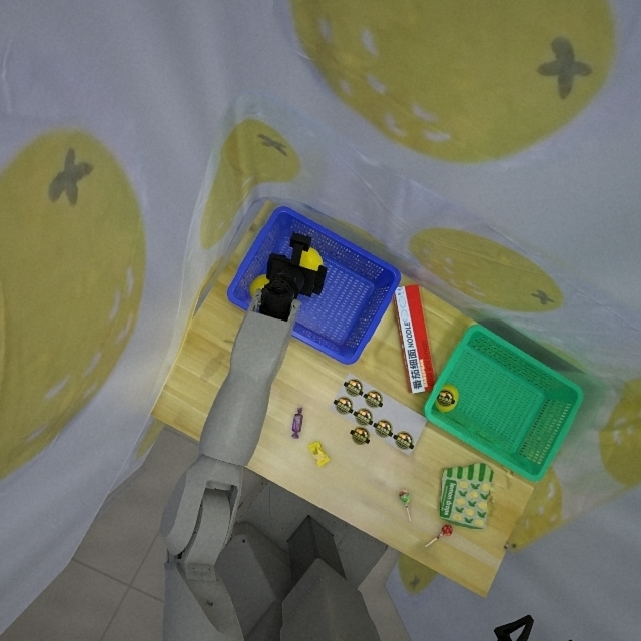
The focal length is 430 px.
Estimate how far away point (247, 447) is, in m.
0.775
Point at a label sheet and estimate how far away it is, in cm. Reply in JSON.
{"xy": [358, 405], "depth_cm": 112.7}
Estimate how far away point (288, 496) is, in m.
1.574
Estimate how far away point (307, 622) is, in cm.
97.1
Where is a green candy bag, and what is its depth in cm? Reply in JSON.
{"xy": [463, 494], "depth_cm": 113.0}
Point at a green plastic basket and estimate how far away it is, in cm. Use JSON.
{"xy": [487, 416], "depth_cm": 115.9}
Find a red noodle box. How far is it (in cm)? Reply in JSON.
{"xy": [404, 295], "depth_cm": 112.9}
